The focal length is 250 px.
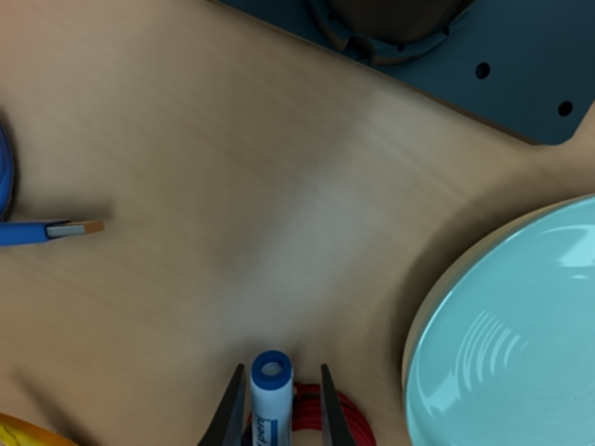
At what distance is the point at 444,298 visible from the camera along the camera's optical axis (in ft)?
0.332

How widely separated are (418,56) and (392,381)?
0.162 metres

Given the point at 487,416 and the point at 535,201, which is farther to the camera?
the point at 487,416

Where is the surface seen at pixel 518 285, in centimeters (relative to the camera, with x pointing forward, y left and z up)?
(12.1, -10.9, -3.1)

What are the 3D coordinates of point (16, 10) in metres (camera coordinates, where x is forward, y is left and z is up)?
(0.096, 0.110, 0.083)

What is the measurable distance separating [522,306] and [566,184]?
0.207 feet

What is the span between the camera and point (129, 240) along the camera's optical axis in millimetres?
119

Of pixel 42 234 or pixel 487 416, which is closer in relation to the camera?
pixel 42 234

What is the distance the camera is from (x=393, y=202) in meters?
0.117

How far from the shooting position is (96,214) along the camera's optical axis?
115 mm

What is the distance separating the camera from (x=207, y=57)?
0.101m

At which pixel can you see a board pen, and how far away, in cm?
[271, 430], 10.4 cm

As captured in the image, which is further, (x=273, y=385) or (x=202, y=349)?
(x=202, y=349)

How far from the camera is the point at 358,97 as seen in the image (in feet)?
0.346

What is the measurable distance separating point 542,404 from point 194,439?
8.08 inches

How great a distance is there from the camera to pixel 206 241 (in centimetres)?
12.0

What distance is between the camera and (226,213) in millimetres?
116

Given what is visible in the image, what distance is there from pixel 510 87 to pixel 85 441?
288 mm
